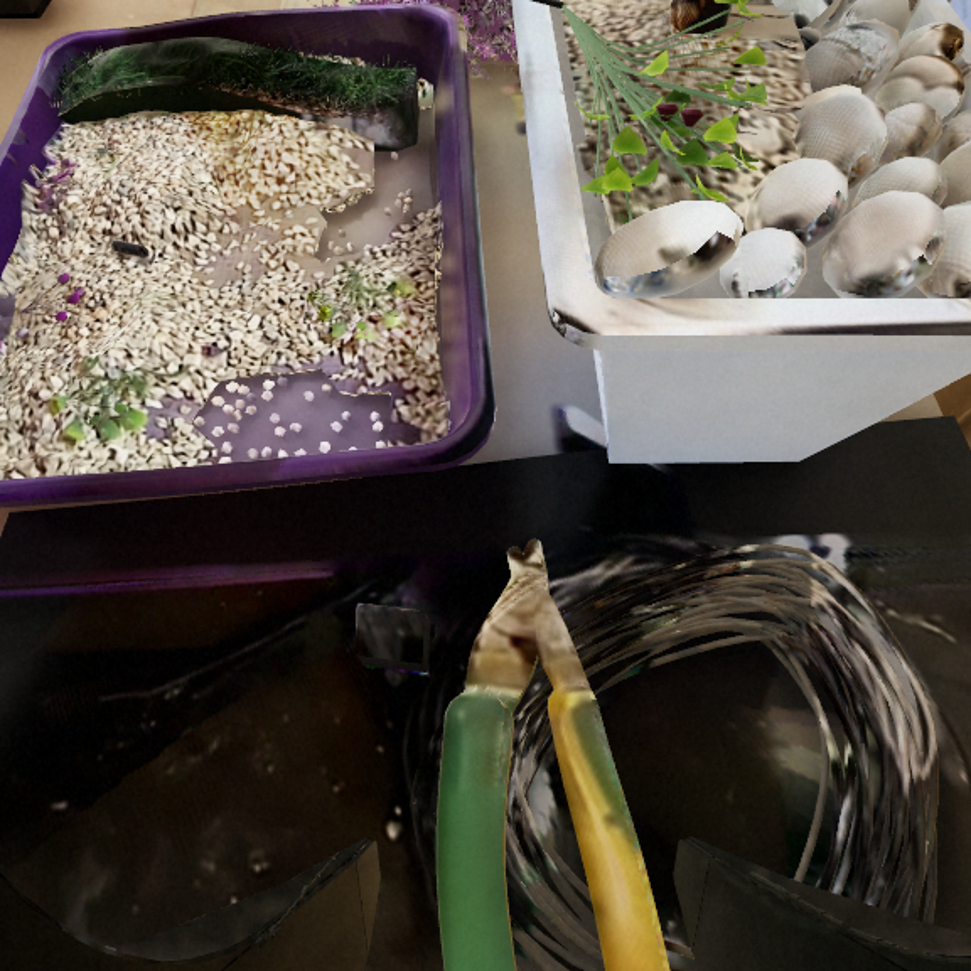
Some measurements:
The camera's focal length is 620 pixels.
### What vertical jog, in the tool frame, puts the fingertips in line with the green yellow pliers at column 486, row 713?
Down: 0.012 m

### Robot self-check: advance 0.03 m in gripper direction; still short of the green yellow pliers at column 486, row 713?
Yes

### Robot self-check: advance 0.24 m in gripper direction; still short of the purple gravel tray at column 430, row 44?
Yes

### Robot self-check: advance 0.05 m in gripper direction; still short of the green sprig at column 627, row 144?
Yes

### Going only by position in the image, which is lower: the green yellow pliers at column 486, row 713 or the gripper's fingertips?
The gripper's fingertips

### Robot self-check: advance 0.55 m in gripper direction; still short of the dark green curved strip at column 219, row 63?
No

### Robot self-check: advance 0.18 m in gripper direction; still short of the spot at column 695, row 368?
No

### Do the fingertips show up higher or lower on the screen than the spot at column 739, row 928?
Higher

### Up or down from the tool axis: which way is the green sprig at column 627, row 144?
Up

